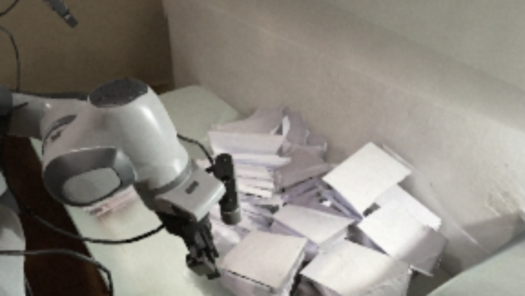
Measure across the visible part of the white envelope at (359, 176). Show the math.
True span ≈ 12.3 cm
Edge pixels: (344, 161), (380, 197)
Apparent span = √((380 - 344)² + (197 - 161)²) = 51 px
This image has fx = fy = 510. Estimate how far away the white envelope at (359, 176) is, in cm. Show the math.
Depth = focal length × true span / apparent span = 510 × 12.3 / 51 = 123.0 cm
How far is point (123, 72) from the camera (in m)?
2.071
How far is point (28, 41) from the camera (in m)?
1.828
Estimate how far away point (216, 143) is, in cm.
136.5
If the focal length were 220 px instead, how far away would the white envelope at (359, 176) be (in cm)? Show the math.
Depth = focal length × true span / apparent span = 220 × 12.3 / 51 = 53.1 cm
